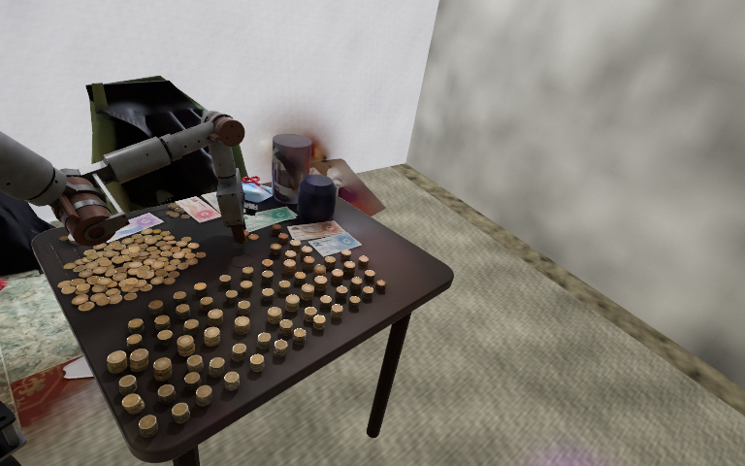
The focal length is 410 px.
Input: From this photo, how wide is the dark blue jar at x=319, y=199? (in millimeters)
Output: 108 mm
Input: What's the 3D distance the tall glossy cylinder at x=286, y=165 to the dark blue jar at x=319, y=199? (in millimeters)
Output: 158 mm
